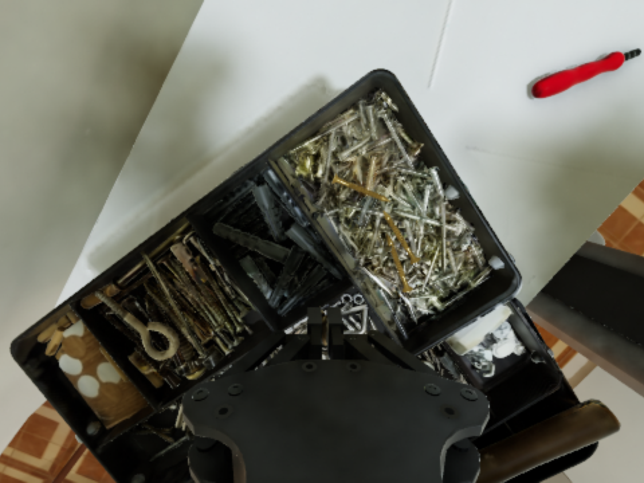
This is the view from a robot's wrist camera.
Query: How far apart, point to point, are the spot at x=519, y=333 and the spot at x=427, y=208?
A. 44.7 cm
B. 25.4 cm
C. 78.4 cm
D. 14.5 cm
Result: D.
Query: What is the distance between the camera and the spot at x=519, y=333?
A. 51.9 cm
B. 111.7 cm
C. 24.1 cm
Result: C.
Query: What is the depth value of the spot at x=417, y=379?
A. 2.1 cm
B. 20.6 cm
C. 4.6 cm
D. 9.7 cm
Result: D.
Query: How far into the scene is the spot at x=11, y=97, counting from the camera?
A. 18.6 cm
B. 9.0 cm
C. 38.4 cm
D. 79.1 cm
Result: A.
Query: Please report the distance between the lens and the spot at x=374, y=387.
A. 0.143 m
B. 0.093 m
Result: B.
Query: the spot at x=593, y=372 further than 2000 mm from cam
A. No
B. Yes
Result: A.
